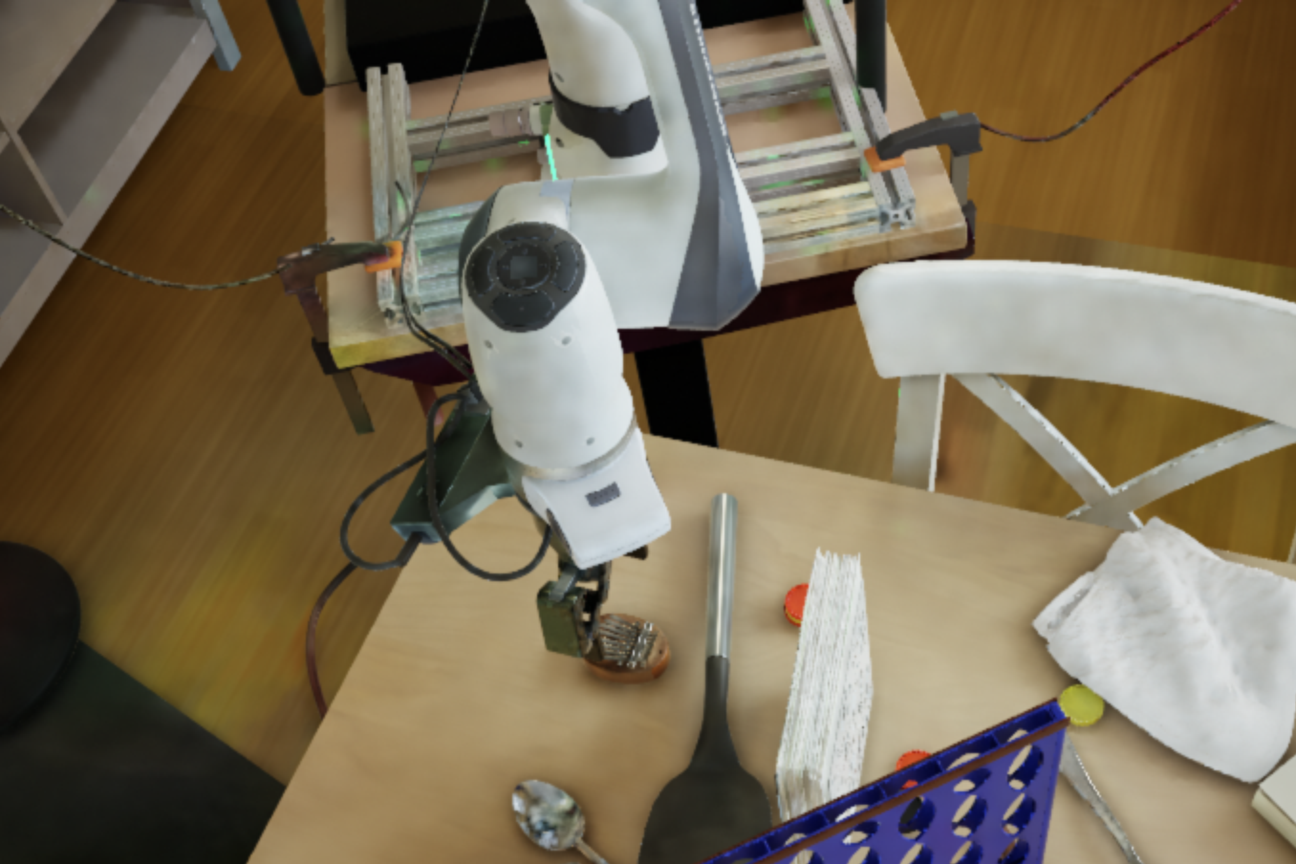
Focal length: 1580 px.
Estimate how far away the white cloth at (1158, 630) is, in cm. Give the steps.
Real size ≈ 17.8 cm
Endpoints: (1067, 588), (1295, 694)
Apparent size = sqrt((1295 - 1067)^2 + (694 - 588)^2) = 251 px
Distance from the camera = focal length * real size / apparent size = 1580 * 17.8 / 251 = 112.0 cm
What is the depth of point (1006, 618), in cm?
120.3
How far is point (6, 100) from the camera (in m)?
2.434
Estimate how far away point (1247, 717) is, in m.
1.109
